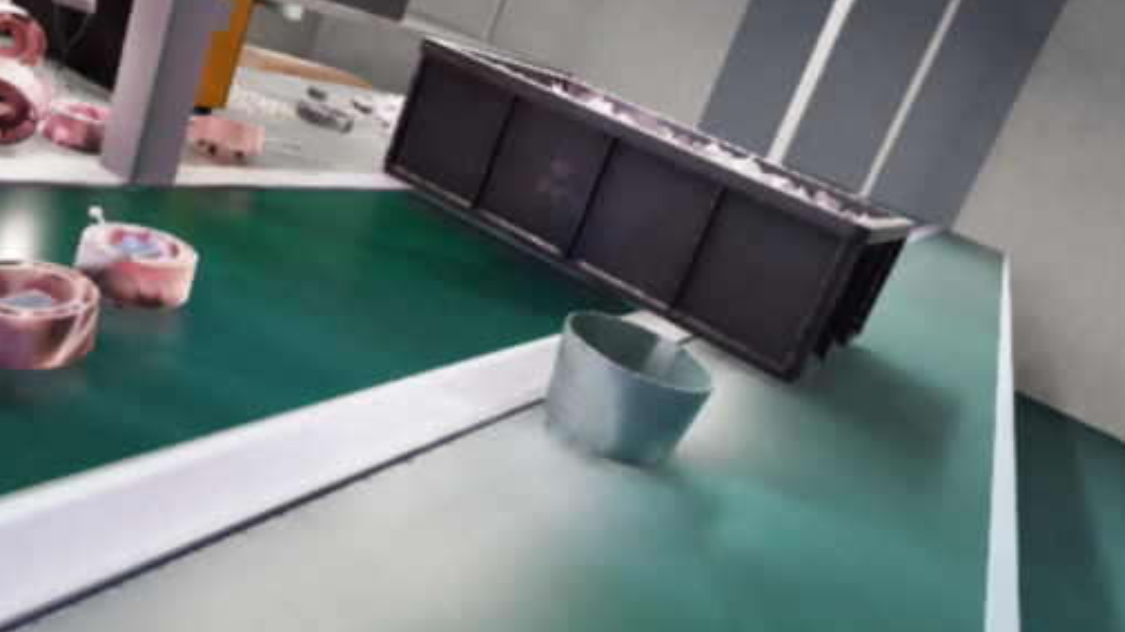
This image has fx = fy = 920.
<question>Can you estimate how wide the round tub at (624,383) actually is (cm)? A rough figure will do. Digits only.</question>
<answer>8</answer>
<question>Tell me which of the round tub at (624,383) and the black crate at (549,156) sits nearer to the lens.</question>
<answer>round tub</answer>
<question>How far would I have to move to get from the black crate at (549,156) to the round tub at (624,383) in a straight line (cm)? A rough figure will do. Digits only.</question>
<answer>43</answer>
